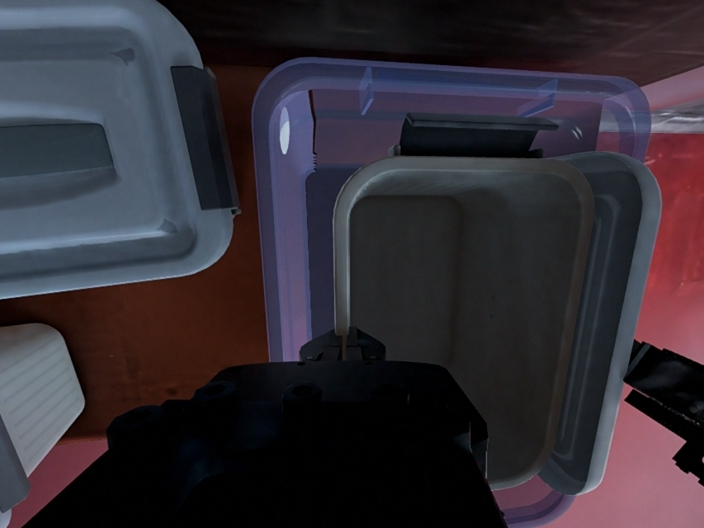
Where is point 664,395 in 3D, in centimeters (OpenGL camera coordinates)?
(18.4, -7.7, -16.9)

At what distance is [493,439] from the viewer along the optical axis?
25.2cm

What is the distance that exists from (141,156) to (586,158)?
11.31 inches

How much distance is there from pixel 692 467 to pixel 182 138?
45.3 centimetres

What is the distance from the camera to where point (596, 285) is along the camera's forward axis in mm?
185

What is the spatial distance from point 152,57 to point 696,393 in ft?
1.23

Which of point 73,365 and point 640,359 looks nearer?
point 640,359

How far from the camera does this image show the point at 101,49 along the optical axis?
0.569ft

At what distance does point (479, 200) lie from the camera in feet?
0.87

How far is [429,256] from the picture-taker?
0.31 meters

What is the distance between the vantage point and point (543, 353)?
216 millimetres

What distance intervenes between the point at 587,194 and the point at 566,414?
0.16m

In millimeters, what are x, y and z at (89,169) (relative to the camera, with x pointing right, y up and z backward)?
(-162, 58, -186)

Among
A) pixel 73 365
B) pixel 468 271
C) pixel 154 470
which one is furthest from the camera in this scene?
pixel 73 365

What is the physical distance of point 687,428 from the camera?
0.20 meters

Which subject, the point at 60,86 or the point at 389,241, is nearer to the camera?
the point at 60,86

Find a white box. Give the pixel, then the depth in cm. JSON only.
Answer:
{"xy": [25, 407], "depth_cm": 27.6}

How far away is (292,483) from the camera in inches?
1.50
